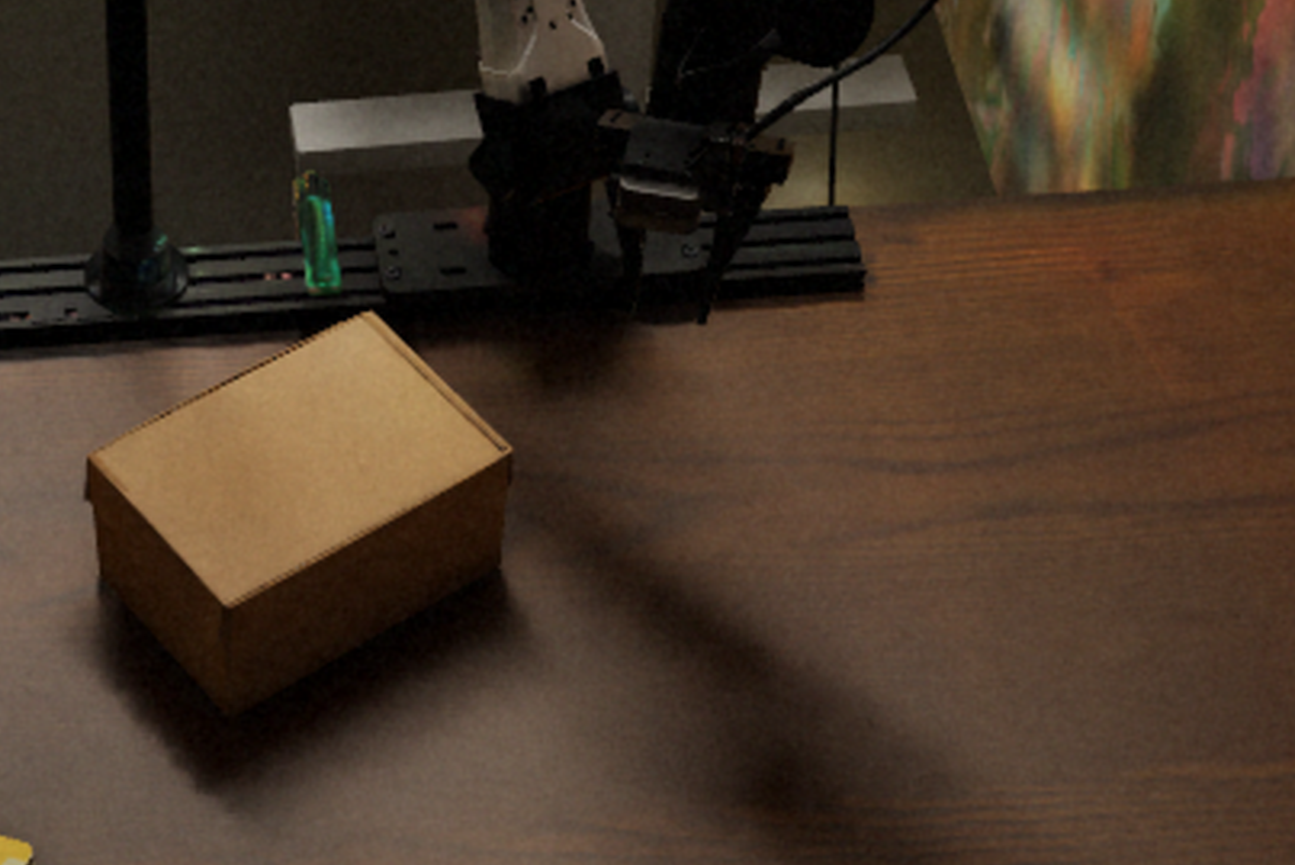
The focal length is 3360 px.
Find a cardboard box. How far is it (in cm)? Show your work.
Location: (303, 496)
Edge pixels: (127, 604), (472, 408)
Size in pixels = sqrt((472 - 127)^2 + (604 - 408)^2) = 397 px
Actual size: about 22.2 cm
Depth = focal length * actual size / size in pixels = 3360 * 22.2 / 397 = 187.9 cm
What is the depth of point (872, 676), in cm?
188.1
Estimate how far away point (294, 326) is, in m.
2.056
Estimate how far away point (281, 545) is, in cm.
180.6
